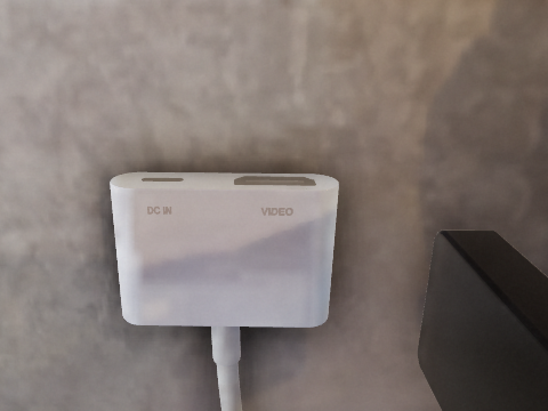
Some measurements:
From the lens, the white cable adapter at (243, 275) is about 8 cm away.
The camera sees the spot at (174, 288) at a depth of 8 cm.
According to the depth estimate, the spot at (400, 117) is 8 cm from the camera.
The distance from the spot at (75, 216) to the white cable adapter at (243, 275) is 3 cm.
